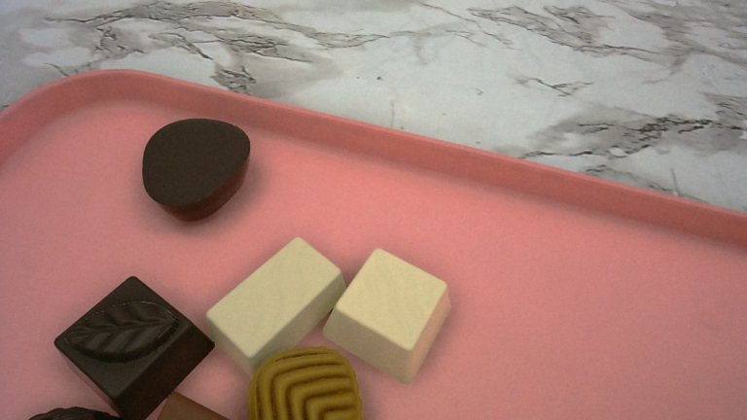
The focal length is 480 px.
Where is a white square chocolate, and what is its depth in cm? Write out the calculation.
Pixel: (396, 315)
Edge pixels: (364, 360), (414, 266)
Apparent size = sqrt((414 - 364)^2 + (360 - 266)^2) = 106 px
Real size: about 2.9 cm
Depth = focal length * real size / apparent size = 480 * 2.9 / 106 = 13.1 cm
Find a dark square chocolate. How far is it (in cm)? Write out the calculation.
Pixel: (109, 337)
Edge pixels: (92, 307), (175, 387)
Apparent size = sqrt((175 - 92)^2 + (387 - 307)^2) = 115 px
Real size: about 2.9 cm
Depth = focal length * real size / apparent size = 480 * 2.9 / 115 = 12.1 cm
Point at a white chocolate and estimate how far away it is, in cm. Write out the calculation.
Pixel: (253, 307)
Edge pixels: (223, 351), (331, 261)
Apparent size = sqrt((331 - 223)^2 + (351 - 261)^2) = 141 px
Real size: about 3.7 cm
Depth = focal length * real size / apparent size = 480 * 3.7 / 141 = 12.6 cm
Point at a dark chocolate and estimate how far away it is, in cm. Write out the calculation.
Pixel: (182, 164)
Edge pixels: (142, 170), (248, 170)
Apparent size = 248 - 142 = 106 px
Real size: about 3.2 cm
Depth = focal length * real size / apparent size = 480 * 3.2 / 106 = 14.5 cm
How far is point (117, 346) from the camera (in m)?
0.111
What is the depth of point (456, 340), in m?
0.136
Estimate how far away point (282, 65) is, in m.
0.213
